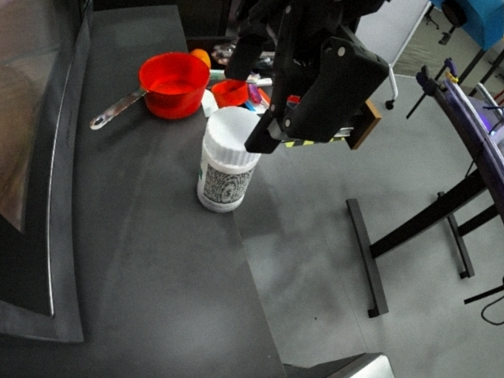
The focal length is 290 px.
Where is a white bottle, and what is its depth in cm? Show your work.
Position in the image: (216, 196)
Endpoints: (199, 171), (247, 185)
Size in pixels = sqrt((247 - 199)**2 + (185 - 171)**2) = 50 px
Actual size ~ 4.8 cm
Distance = focal length * actual size / size in pixels = 290 * 4.8 / 50 = 27.8 cm
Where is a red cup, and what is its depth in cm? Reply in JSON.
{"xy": [182, 92], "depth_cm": 38.8}
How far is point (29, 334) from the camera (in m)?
0.105
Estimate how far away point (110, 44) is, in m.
0.428
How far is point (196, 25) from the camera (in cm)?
61.7
